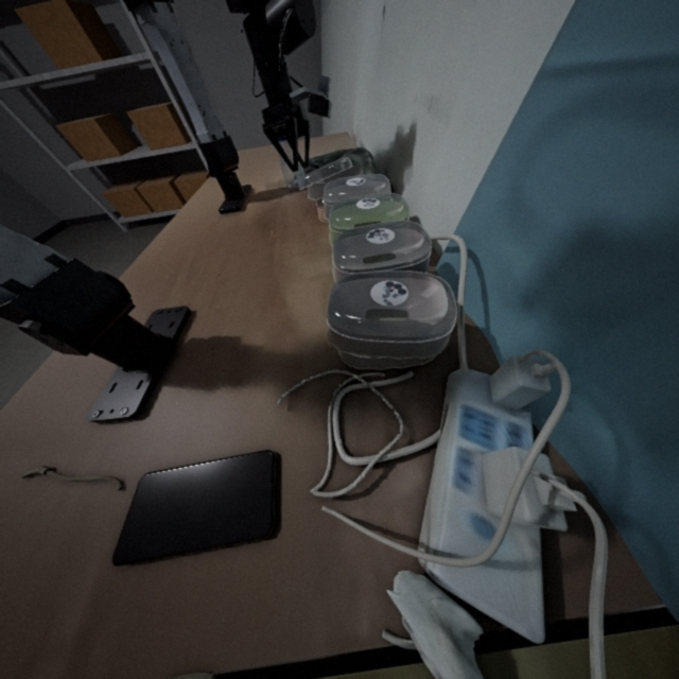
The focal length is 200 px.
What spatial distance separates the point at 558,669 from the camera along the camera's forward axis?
0.134 m

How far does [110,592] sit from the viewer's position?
17.7 cm

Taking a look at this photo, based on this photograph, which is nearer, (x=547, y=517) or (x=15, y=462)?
(x=547, y=517)

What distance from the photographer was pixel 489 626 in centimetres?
14.5

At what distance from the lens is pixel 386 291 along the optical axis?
0.689 feet

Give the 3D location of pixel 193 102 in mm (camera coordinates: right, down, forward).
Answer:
(-353, -573, 486)

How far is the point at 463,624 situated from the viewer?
0.422 feet

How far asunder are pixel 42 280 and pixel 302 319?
0.266m

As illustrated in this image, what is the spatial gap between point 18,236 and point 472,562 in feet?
1.414

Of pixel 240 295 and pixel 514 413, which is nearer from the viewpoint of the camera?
pixel 514 413

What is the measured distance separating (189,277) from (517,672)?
2.171 feet

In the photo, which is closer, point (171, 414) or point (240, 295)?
point (171, 414)

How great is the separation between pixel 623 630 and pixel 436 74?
2.358 ft

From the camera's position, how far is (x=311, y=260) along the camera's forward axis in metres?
0.434

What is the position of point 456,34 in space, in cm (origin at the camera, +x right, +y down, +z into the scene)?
(18.2, -47.3, 31.2)

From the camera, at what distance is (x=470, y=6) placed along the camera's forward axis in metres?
0.284

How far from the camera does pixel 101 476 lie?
0.748ft
